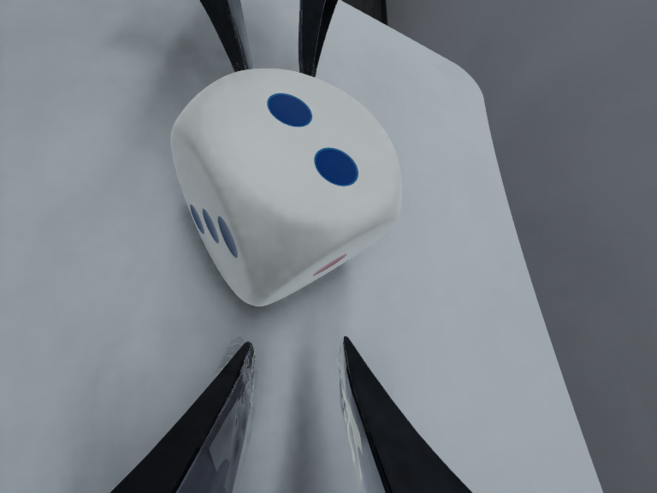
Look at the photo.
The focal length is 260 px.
Question: What's the camera depth reading for the white die seen at (322, 176)?
Answer: 0.091 m.

Question: Which has the lower depth value, the surface at (461, 98) or the surface at (490, 331)?
Answer: The surface at (490, 331) is closer to the camera.

Question: Relative to the camera, is the surface at (303, 448) nearer than the surface at (500, 98)? (Y/N)
Answer: Y

Question: Next, the distance between the surface at (461, 98) and the white die seen at (322, 176).
Answer: Estimated: 0.367 m.

Question: How far back from the lens is the surface at (91, 436)?
Answer: The camera is 0.102 m from the surface at (91, 436).

Question: Less than 0.19 m between the lens and the surface at (266, 413)? (Y/N)
Answer: Y

